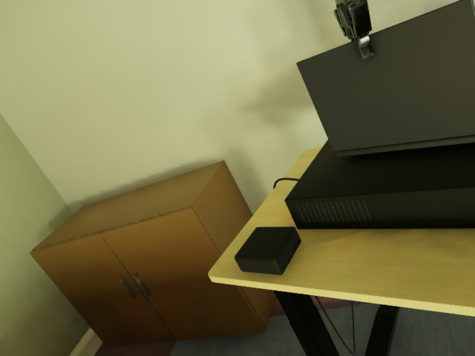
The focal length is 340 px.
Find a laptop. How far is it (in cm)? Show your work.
Location: (438, 102)
Opposite edges: (386, 28), (431, 146)
Apparent size = sqrt((431 - 386)^2 + (146 - 28)^2) = 126 px
Actual size: about 24.5 cm
Distance = focal length * actual size / apparent size = 340 * 24.5 / 126 = 66.1 cm
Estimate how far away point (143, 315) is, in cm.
187.6
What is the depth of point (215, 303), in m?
1.68
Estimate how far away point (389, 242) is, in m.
0.66
